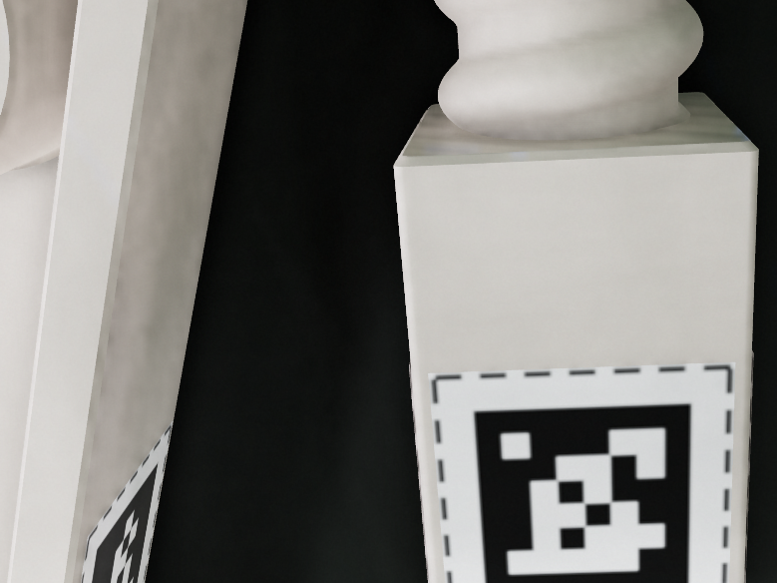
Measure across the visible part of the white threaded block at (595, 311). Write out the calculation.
Actual size ≈ 3.0 cm
Edges: (406, 311), (753, 311)
Size in pixels = 753 - 406 = 347 px
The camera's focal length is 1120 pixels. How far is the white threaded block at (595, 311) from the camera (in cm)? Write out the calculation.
Depth = focal length * actual size / size in pixels = 1120 * 3.0 / 347 = 9.7 cm
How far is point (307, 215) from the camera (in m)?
0.125
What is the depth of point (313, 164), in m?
0.123
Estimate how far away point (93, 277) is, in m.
0.094
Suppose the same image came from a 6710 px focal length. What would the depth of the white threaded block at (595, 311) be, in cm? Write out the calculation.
Depth = focal length * actual size / size in pixels = 6710 * 3.0 / 347 = 58.0 cm
